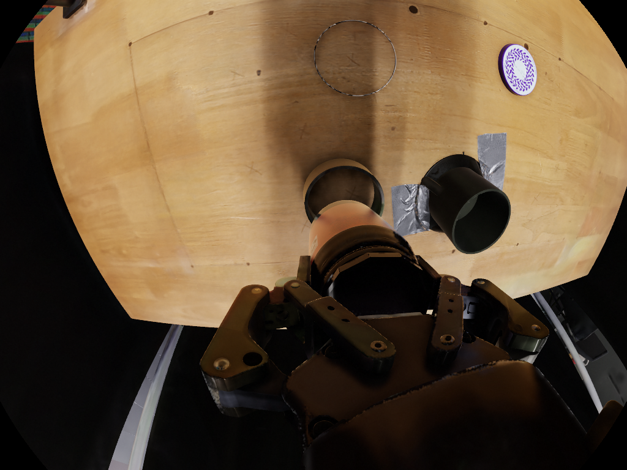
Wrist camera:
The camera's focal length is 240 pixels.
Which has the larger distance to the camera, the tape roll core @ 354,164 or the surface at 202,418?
The surface at 202,418 lies farther out.
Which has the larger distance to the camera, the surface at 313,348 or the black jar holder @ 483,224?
The black jar holder @ 483,224 lies farther out.
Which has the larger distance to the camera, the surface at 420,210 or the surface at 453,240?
The surface at 420,210 lies farther out.
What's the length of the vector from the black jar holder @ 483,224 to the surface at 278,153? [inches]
My estimate is 9.8 inches.
